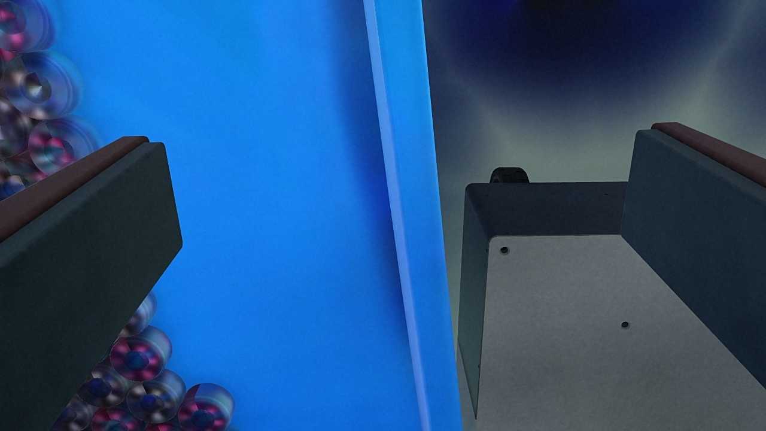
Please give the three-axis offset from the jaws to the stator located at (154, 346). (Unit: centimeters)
Left 14.6cm, down 18.0cm and forward 18.6cm.
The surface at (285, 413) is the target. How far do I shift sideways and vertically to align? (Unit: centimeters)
Left 7.0cm and down 24.8cm.
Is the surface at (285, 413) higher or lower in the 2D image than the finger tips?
Lower.
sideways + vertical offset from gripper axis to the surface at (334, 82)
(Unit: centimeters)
Left 2.8cm and down 1.9cm.
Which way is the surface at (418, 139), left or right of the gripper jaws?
Right.
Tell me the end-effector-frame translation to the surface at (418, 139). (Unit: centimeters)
Right 1.3cm, down 2.9cm and forward 12.3cm.
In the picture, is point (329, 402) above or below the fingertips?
Below.
